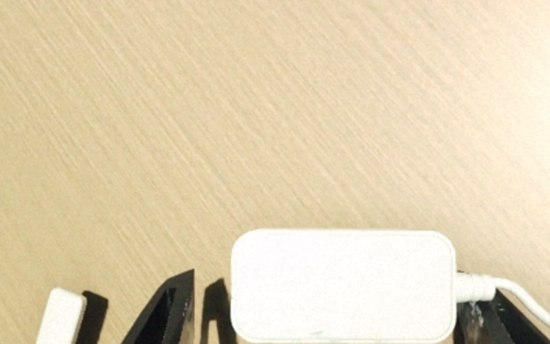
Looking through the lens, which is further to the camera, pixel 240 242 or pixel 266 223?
pixel 266 223

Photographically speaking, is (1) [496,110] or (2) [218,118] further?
(2) [218,118]

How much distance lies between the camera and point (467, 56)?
0.189m

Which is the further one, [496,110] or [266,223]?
[266,223]

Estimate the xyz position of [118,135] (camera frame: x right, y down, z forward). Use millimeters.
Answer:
(-60, -14, 234)

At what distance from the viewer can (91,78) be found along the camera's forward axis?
0.786 feet

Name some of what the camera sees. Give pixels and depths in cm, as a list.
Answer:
- white cord (513, 286): 15.3 cm
- white adapter (332, 301): 14.8 cm

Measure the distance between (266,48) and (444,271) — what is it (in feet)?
0.340

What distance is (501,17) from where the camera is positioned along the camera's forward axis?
18.6cm

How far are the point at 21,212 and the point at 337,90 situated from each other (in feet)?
0.458

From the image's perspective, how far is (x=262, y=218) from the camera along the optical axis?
210 millimetres

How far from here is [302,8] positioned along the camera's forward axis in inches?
8.24

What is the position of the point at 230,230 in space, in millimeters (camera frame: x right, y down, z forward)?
(-16, 21, 214)

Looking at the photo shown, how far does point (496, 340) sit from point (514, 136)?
0.227 feet

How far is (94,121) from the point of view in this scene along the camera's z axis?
23.8 cm

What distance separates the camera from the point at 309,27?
0.208m

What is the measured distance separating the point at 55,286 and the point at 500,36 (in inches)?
7.34

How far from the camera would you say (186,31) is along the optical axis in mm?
225
